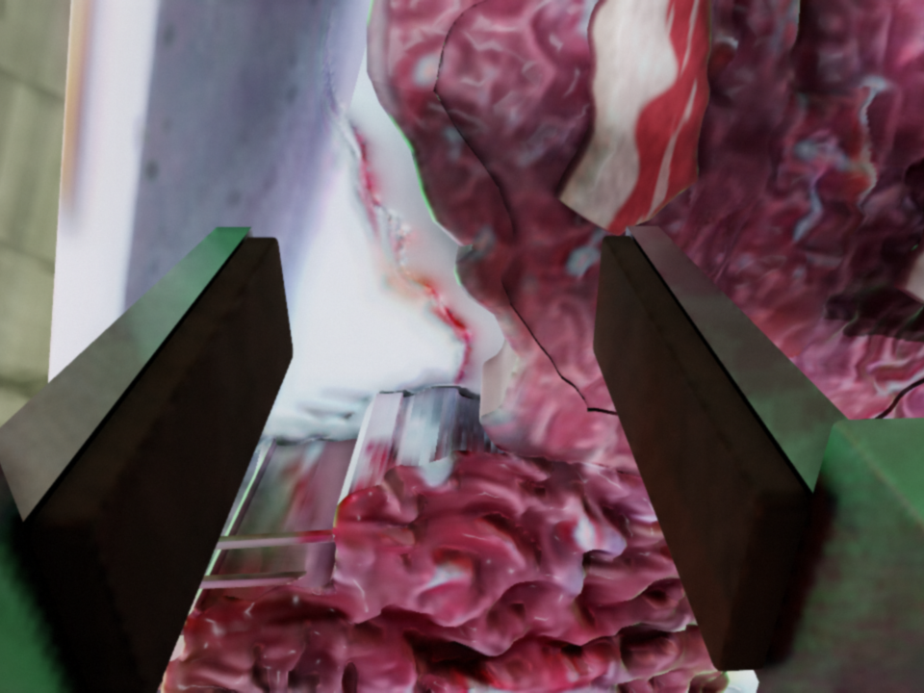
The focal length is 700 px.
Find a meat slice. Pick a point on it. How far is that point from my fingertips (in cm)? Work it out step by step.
Where the fingertips would meet: pixel (444, 295), depth ~ 8.2 cm
Meat slice: pixel (616, 193), depth ~ 13.2 cm
Ahead = object depth - fingertip depth = 13.2 - 8.2 = 5.0 cm
Right of the fingertips ~ 2.7 cm
Down from the fingertips ~ -2.3 cm
Distance = sqrt(ahead**2 + right**2 + down**2) = sqrt(5.0**2 + 2.7**2 + (-2.3)**2) = 6.1 cm
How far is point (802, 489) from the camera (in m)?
0.041
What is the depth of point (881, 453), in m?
0.035
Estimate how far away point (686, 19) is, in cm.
11.9
